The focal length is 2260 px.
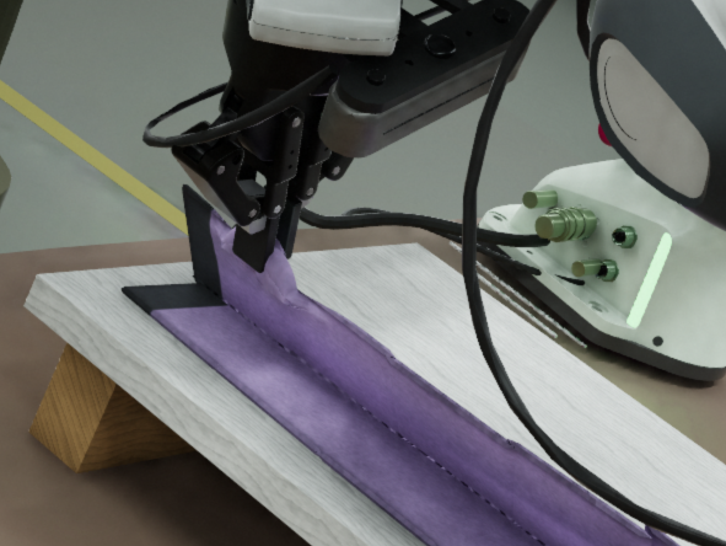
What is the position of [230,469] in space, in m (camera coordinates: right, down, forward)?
(-0.065, 0.097, 1.113)

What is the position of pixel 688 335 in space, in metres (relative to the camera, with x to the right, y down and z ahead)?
(0.245, 0.047, 1.701)

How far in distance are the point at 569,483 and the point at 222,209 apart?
0.21 metres

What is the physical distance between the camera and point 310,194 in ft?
3.71

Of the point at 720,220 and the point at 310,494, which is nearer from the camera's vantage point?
the point at 720,220

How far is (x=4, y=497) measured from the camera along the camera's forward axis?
1147 millimetres

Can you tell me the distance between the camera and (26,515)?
1140mm

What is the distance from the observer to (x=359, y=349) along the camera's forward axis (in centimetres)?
114.2

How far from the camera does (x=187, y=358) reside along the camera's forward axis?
116.7 centimetres

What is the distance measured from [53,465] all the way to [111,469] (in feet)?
0.12

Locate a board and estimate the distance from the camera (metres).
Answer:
(140, 381), 1.144 metres

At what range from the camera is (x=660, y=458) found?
1.32 meters

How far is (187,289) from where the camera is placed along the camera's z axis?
1234 mm

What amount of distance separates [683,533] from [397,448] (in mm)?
298

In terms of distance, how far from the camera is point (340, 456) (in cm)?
112.9

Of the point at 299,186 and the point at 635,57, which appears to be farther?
the point at 299,186

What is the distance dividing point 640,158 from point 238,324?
1.411 ft

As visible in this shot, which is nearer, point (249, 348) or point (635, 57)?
point (635, 57)

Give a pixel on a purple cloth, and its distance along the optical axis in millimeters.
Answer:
[504,517], 1149 millimeters
